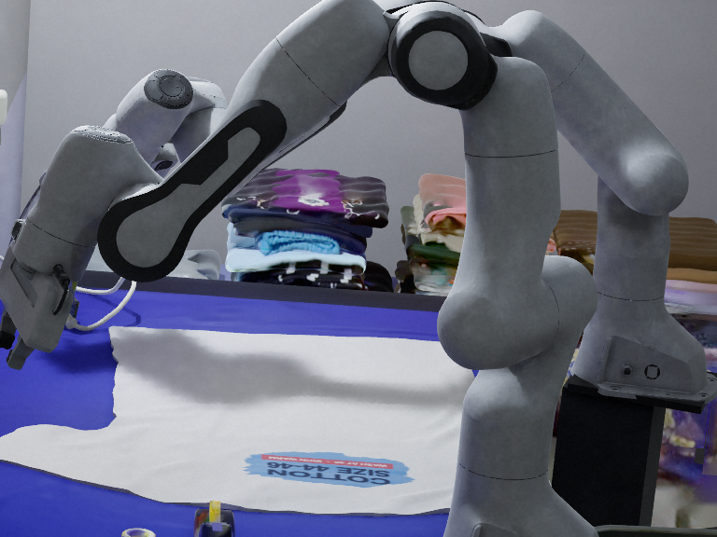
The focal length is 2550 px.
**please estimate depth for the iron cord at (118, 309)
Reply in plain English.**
The iron cord at (118, 309) sits 3.90 metres from the camera.

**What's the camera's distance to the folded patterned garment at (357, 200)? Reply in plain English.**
From where the picture was taken, the folded patterned garment at (357, 200) is about 4.30 metres away.

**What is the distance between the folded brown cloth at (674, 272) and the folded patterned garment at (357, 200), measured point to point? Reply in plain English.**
Going straight from the folded brown cloth at (674, 272) to the folded patterned garment at (357, 200) covers 0.55 metres.

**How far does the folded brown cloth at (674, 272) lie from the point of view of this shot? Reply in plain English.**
The camera is separated from the folded brown cloth at (674, 272) by 4.30 metres.

